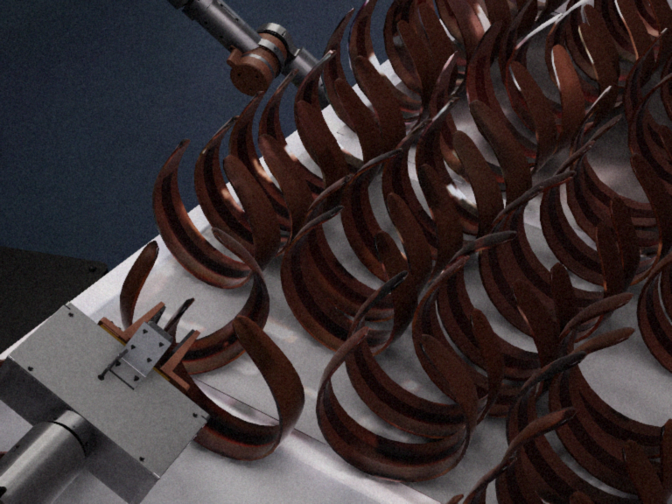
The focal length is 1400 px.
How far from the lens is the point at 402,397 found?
1.245 m

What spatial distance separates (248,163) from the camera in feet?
4.802

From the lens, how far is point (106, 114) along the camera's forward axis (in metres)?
2.958

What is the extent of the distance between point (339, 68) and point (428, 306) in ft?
1.449

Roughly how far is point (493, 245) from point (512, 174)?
18.1cm

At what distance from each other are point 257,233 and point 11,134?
1.725m

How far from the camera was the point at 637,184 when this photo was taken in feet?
4.929

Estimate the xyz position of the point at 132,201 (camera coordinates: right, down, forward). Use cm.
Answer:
(-39.6, -9.8, 271.7)

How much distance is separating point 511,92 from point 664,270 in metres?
0.369

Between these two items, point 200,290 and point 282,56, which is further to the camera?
point 282,56

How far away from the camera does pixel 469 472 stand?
3.902 feet

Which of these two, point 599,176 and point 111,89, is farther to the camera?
point 111,89

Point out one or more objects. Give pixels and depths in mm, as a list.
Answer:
- headband [219,432]: 1220 mm

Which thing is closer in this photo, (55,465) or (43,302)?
(55,465)

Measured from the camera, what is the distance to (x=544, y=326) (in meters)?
1.161

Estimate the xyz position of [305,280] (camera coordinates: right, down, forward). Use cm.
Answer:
(-2.9, 2.7, 132.2)

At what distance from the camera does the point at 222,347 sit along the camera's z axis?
4.265 ft

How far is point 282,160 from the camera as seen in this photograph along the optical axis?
1.335 metres
